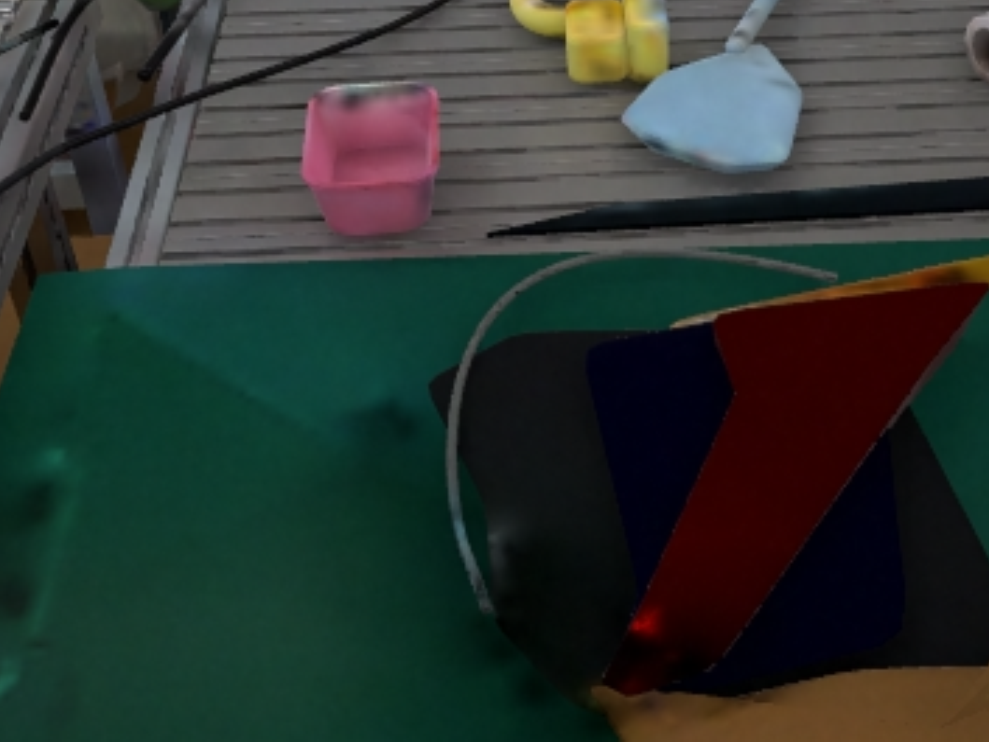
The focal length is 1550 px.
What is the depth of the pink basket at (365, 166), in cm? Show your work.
True size ≈ 8.0 cm
Edge pixels: (302, 158), (439, 158)
Size in the image = 439 − 302 = 137 px
Distance from the camera = focal length × true size ÷ size in the image = 1550 × 8.0 ÷ 137 = 90.5 cm
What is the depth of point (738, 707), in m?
0.642
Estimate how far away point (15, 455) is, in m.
0.773
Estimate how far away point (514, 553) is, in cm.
71.6
